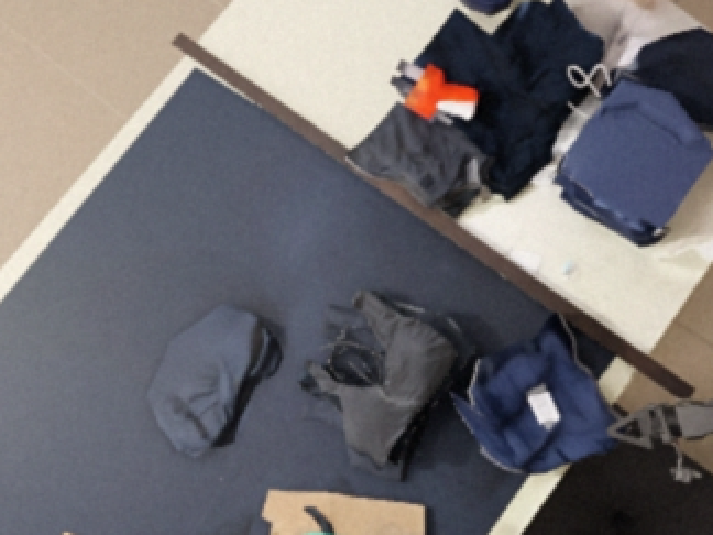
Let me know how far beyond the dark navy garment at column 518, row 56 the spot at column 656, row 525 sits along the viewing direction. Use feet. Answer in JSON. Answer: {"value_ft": 1.5}
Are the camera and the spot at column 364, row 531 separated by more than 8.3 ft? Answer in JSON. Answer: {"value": false}
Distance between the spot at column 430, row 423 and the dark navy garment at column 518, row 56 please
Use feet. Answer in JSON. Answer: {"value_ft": 2.6}
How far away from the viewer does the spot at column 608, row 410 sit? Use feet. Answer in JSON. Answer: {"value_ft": 4.4}
